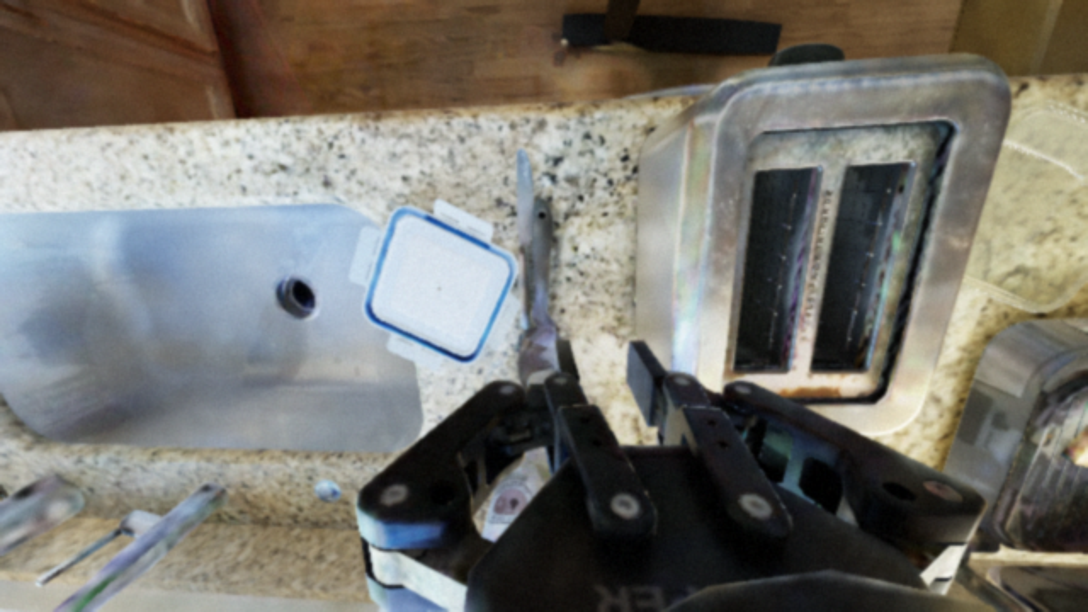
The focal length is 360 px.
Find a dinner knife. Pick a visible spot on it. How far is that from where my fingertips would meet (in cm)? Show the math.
Where the fingertips would meet: pixel (598, 360), depth ~ 17.1 cm
Dinner knife: pixel (524, 289), depth ~ 45.5 cm
Ahead = object depth - fingertip depth = 45.5 - 17.1 = 28.4 cm
Right of the fingertips ~ -5.0 cm
Down from the fingertips ~ -4.6 cm
Total distance = sqrt(ahead**2 + right**2 + down**2) = sqrt(28.4**2 + (-5.0)**2 + (-4.6)**2) = 29.2 cm
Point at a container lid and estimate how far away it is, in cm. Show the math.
Location: (451, 318)
Opposite edges: (395, 209), (479, 355)
Size in pixels = sqrt((479 - 395)**2 + (355 - 209)**2) = 168 px
True size ~ 21.1 cm
Depth = focal length * true size / size in pixels = 360 * 21.1 / 168 = 45.2 cm
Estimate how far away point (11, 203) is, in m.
0.48
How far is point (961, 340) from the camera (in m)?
0.44
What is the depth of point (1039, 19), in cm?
40.6
